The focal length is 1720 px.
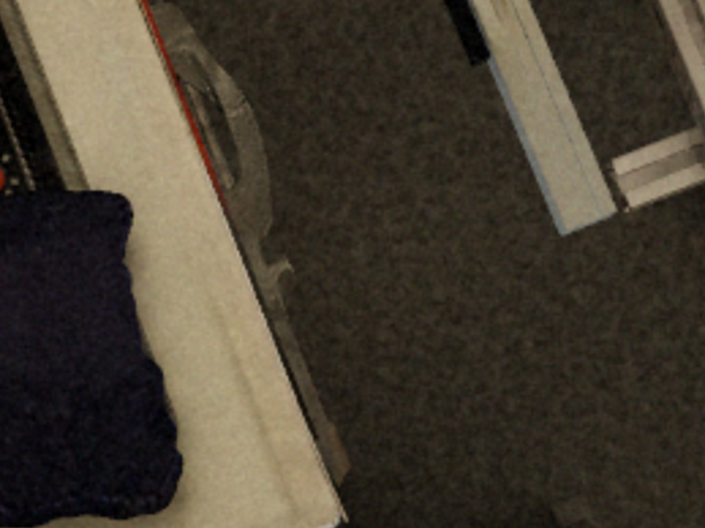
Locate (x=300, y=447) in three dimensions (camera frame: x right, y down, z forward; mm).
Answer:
(-20, 70, 650)

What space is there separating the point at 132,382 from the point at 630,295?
0.759 meters

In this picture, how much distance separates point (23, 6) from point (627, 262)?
0.756m

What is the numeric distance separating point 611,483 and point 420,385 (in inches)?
6.47

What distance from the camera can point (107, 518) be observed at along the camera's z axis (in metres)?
0.649

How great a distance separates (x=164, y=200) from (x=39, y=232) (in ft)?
0.173

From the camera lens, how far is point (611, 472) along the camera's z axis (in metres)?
1.322

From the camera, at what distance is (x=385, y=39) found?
1.354 meters

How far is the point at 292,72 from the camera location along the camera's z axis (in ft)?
4.438

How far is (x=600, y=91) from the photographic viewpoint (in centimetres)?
134.7

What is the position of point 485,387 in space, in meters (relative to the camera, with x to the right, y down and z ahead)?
(0.103, 0.096, 1.329)

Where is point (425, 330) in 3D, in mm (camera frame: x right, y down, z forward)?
(57, 52, 1333)

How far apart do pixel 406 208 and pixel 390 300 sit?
2.89 inches

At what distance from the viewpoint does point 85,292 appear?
0.632 m

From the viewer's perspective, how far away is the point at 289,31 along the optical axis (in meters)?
1.356

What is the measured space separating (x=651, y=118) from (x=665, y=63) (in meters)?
0.044

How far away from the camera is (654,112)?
4.414ft

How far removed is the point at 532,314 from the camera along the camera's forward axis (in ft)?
4.374
